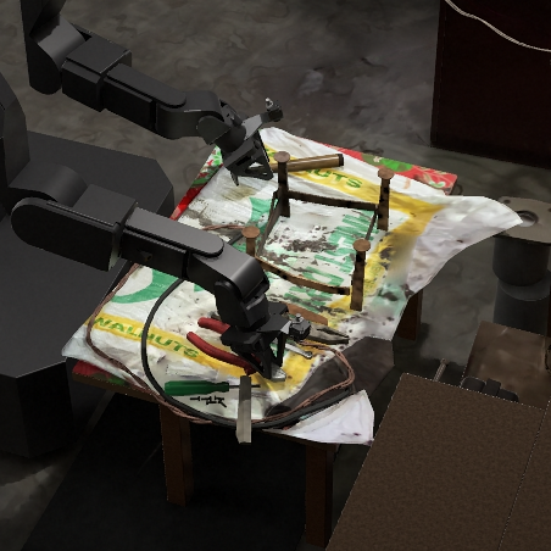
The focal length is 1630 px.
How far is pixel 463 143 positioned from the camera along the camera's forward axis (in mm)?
3494

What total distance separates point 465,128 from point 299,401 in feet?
3.722

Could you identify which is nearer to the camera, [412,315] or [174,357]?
[174,357]

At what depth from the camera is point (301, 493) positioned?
284.4cm

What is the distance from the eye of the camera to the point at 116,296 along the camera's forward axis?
8.871ft

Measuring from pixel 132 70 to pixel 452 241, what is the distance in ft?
2.053

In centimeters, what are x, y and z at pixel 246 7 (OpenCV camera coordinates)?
(-6.9, -64.3, 391.6)

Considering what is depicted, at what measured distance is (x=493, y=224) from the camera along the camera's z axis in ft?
9.146

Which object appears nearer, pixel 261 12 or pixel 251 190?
pixel 251 190

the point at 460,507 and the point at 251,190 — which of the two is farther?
the point at 251,190

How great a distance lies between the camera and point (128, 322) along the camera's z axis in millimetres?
2660

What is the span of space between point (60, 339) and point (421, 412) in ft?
3.565

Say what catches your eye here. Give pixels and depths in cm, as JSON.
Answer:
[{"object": "red handled pliers", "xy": [233, 359], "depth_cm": 256.0}, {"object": "wooden handled hammer", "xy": [315, 165], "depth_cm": 291.5}, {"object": "black cable", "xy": [143, 355], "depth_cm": 259.1}, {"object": "grey flat file", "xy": [246, 438], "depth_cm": 245.2}, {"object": "dark cloth", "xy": [376, 352], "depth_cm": 259.5}, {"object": "brown twisted wire", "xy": [140, 383], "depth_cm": 255.5}]

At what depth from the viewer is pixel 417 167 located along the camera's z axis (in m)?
2.940

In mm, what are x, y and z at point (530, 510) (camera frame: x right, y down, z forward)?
(274, 251, 1747)

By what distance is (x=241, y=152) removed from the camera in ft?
9.260

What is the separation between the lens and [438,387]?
6.155 feet

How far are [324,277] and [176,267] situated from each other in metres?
0.354
